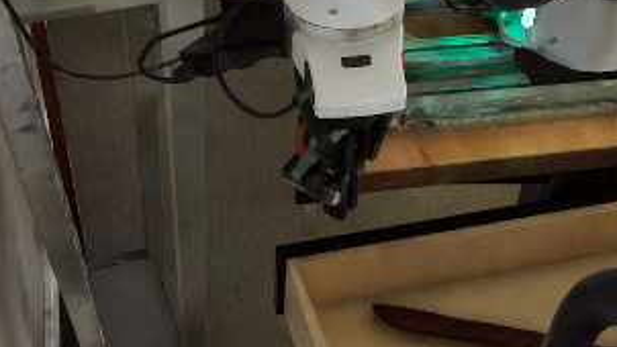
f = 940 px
[request] What is the depth value of the wooden hanger located at (493, 339)?
[reply] 84.9 centimetres
[request] How far is the surface at (601, 343) from me, looking through this camera?
[reply] 87.2 centimetres
[request] What is the depth value of the surface at (581, 254)?
[reply] 94.0 centimetres
[request] Guess how far the surface at (591, 205) is from the lens.
[reply] 90.4 centimetres
[request] Does the camera see the surface at (599, 172) at a greater distance than the surface at (287, 256)? Yes or no?
[reply] yes
[request] If I'm looking through this camera, how far away is the surface at (415, 290)?
[reply] 90.7 centimetres
